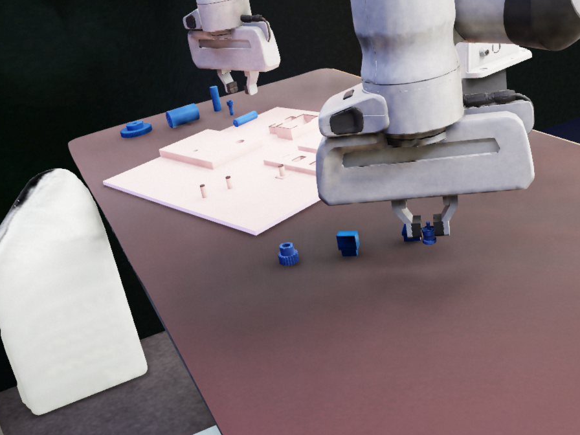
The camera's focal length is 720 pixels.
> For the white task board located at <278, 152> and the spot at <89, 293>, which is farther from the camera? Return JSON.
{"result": "spot at <89, 293>"}
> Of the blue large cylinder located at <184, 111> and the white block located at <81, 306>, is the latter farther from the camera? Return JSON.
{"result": true}
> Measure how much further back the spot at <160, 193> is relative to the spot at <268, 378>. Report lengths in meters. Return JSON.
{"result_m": 0.44}
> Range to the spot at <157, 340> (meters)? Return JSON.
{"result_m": 2.29}
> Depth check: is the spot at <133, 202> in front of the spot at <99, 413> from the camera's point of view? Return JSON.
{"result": true}
